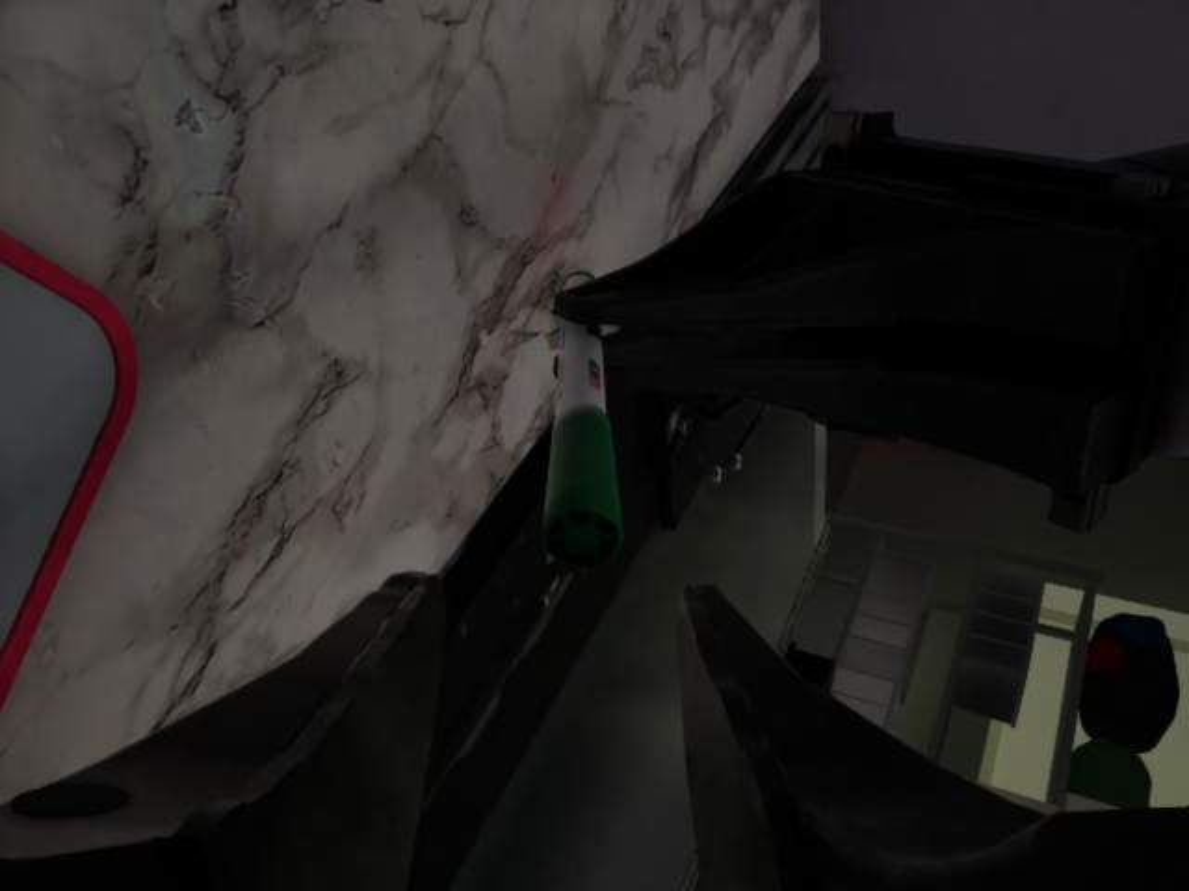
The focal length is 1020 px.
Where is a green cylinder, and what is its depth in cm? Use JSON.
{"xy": [580, 515], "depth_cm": 15.6}
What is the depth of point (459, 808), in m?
0.475
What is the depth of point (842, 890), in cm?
6.4
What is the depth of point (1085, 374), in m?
0.224
